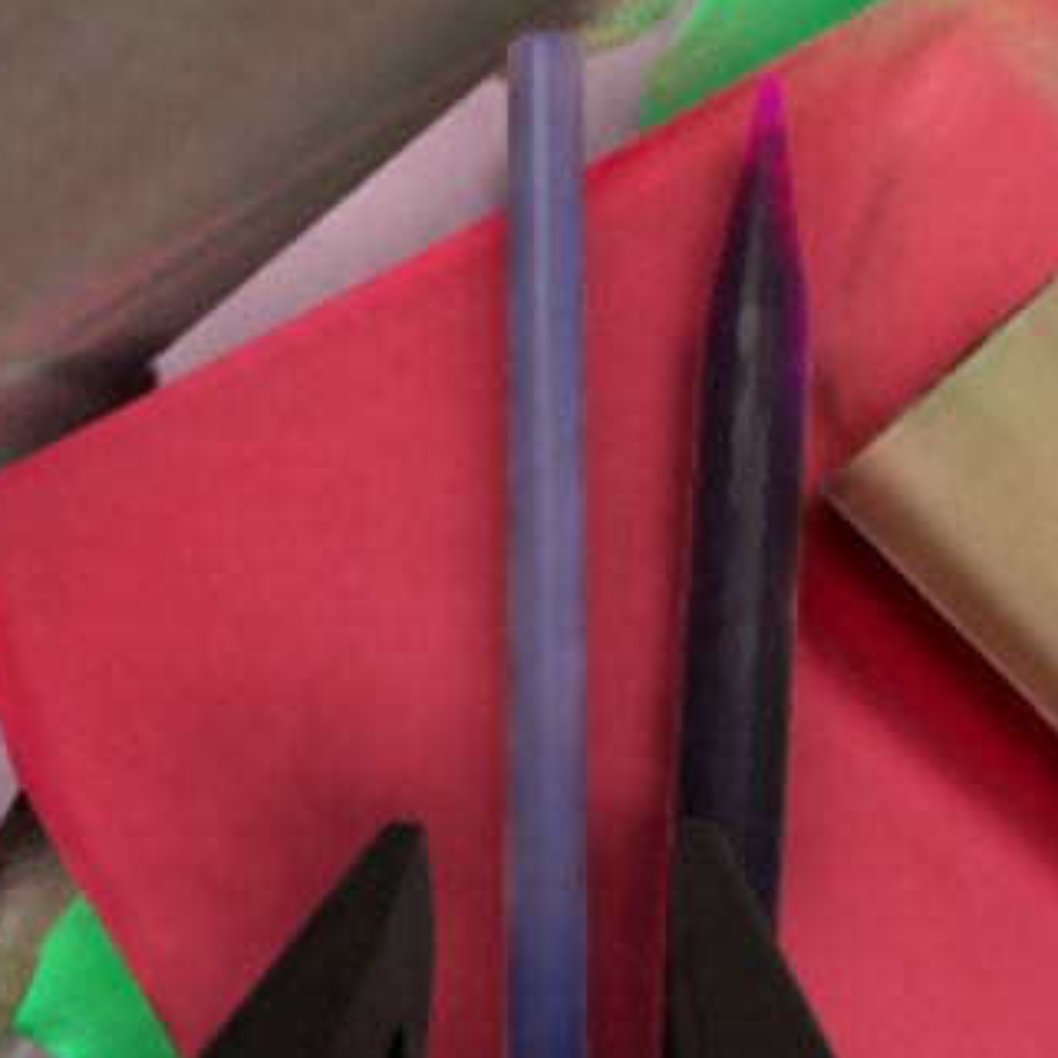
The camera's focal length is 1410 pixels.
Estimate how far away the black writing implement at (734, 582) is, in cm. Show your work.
True span ≈ 1.1 cm
Endpoints: (686, 579), (797, 586)
Span in pixels = √((797 − 686)² + (586 − 579)²) = 111 px
Depth = focal length × true span / span in pixels = 1410 × 1.1 / 111 = 14.0 cm
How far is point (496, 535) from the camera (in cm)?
15.3
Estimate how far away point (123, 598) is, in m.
0.143
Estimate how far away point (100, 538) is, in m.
0.142
